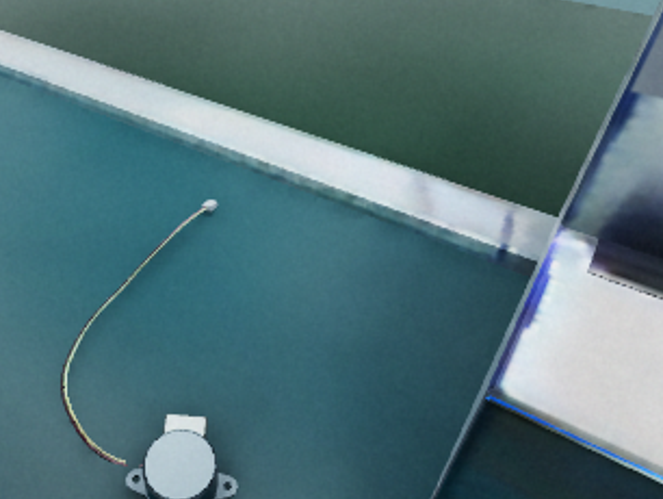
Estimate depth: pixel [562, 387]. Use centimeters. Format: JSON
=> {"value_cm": 11.2}
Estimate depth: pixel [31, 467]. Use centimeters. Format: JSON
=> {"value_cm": 17.7}
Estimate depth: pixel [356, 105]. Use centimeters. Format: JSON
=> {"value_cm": 39.8}
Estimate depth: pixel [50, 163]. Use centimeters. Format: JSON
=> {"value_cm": 31.7}
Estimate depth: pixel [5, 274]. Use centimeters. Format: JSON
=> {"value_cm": 24.5}
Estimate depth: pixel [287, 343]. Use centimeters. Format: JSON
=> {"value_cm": 23.2}
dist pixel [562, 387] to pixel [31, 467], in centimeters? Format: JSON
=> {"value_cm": 16.8}
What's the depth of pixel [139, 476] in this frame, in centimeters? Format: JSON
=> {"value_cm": 17.5}
